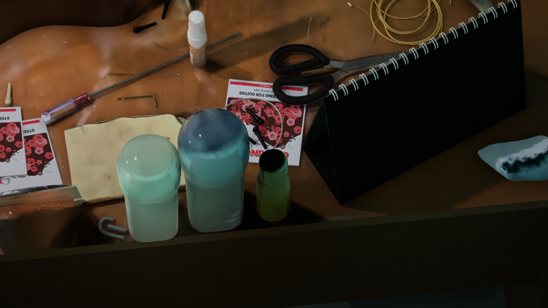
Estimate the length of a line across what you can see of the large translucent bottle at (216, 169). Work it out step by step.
Physical size ≈ 6.8 cm
Opposite edges: (184, 173), (247, 166)
Size in pixels = √((247 − 184)² + (173 − 166)²) = 63 px
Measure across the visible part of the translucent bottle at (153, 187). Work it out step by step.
Physical size ≈ 6.2 cm
Opposite edges: (121, 190), (179, 185)
Size in pixels = √((179 − 121)² + (190 − 185)²) = 58 px
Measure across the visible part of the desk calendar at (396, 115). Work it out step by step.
Physical size ≈ 27.4 cm
Opposite edges: (311, 160), (523, 49)
Size in pixels = √((523 − 311)² + (160 − 49)²) = 239 px
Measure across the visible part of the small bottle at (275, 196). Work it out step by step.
Physical size ≈ 3.7 cm
Opposite edges: (256, 196), (289, 196)
Size in pixels = 289 − 256 = 33 px
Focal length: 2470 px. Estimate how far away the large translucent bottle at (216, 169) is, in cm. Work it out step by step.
Depth = focal length × physical size / size in pixels = 2470 × 6.8 / 63 = 266.6 cm
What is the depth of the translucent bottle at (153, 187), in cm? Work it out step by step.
Depth = focal length × physical size / size in pixels = 2470 × 6.2 / 58 = 264.0 cm
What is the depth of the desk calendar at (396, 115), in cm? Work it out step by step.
Depth = focal length × physical size / size in pixels = 2470 × 27.4 / 239 = 283.2 cm
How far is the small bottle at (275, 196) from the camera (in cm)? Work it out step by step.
Depth = focal length × physical size / size in pixels = 2470 × 3.7 / 33 = 276.9 cm
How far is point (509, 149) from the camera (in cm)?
281.4
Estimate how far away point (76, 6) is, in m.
2.882
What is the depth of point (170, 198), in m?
2.683
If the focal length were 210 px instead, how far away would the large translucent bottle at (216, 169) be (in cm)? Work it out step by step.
Depth = focal length × physical size / size in pixels = 210 × 6.8 / 63 = 22.7 cm
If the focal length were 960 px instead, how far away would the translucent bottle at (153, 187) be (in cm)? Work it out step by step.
Depth = focal length × physical size / size in pixels = 960 × 6.2 / 58 = 102.6 cm
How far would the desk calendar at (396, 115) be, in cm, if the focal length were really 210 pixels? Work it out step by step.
Depth = focal length × physical size / size in pixels = 210 × 27.4 / 239 = 24.1 cm
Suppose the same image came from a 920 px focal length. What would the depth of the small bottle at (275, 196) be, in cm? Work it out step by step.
Depth = focal length × physical size / size in pixels = 920 × 3.7 / 33 = 103.2 cm
